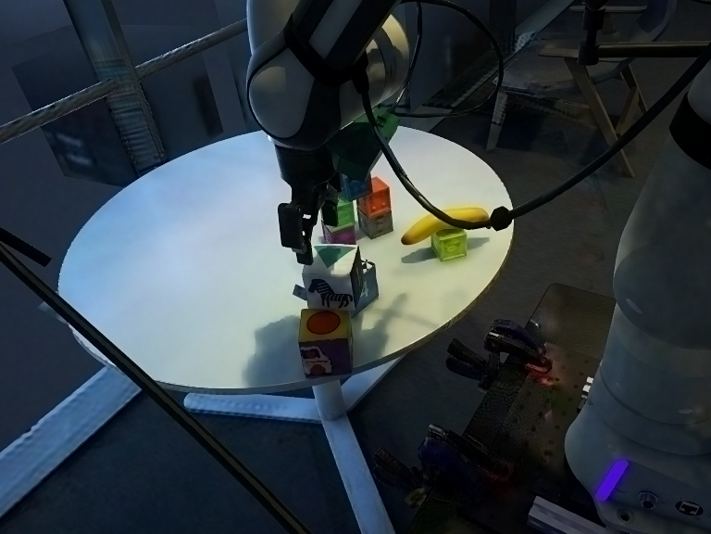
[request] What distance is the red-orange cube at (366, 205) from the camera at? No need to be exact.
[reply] 44 inches or so.
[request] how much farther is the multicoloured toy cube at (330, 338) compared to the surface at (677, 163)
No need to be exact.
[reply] That's about 18 inches.
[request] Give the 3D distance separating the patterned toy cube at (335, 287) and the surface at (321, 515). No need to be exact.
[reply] Just about 35 inches.
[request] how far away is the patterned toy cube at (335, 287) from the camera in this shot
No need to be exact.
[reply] Around 33 inches.
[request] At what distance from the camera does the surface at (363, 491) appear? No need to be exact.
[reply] Somewhere near 58 inches.
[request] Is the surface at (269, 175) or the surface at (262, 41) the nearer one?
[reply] The surface at (262, 41) sits closer.
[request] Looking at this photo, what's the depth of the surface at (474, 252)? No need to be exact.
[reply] 43 inches, roughly.
